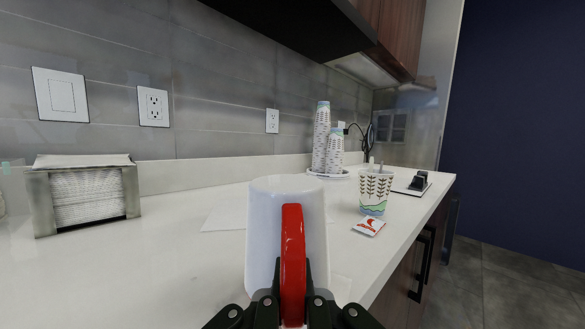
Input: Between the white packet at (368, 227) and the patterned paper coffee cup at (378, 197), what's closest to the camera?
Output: the white packet
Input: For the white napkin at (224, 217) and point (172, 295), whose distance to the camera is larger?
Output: the white napkin at (224, 217)
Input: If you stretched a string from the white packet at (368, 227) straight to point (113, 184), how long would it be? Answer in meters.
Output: ~0.535 meters
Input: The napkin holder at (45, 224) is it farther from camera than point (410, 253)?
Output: nope
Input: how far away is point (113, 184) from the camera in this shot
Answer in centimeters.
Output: ~37.0 centimeters
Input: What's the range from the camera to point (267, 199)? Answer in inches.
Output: ~5.9 inches
